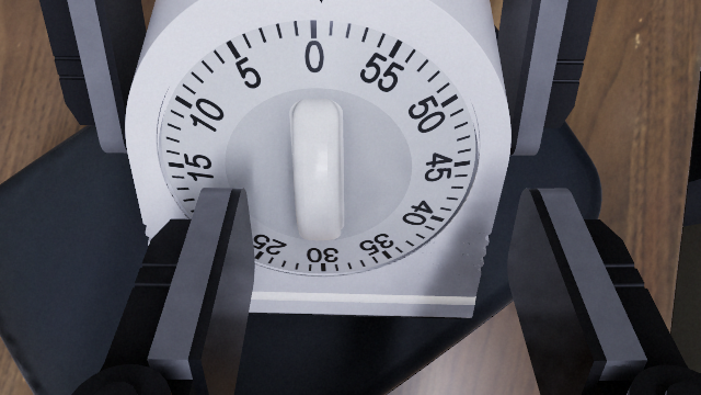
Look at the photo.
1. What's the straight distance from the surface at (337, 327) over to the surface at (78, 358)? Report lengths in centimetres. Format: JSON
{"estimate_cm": 9.7}
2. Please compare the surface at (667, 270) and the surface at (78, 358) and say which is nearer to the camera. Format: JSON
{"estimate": "surface at (78, 358)"}
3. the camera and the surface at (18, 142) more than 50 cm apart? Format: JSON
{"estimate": false}
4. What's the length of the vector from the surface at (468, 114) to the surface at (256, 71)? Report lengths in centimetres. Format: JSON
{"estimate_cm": 4.1}
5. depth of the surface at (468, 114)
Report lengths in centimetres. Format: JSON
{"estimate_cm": 12.3}
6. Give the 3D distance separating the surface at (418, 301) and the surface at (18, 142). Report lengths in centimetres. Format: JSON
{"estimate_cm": 25.7}
